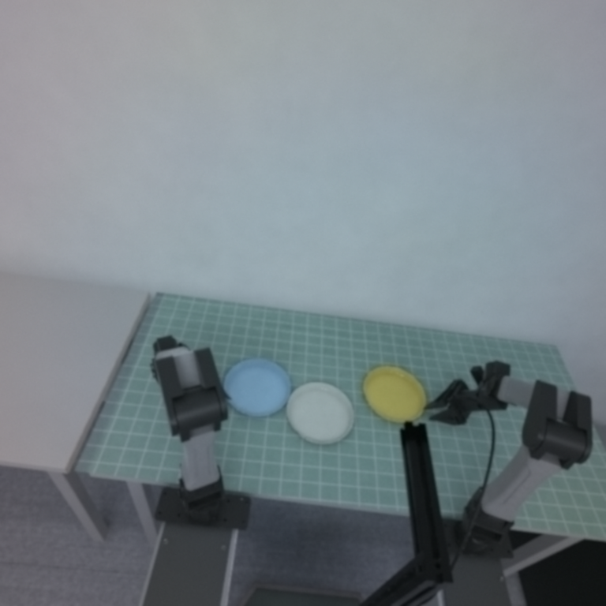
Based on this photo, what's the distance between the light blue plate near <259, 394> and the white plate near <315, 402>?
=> 155 mm
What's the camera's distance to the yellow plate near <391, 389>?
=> 1232 mm
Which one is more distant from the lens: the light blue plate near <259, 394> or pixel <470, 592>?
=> the light blue plate near <259, 394>
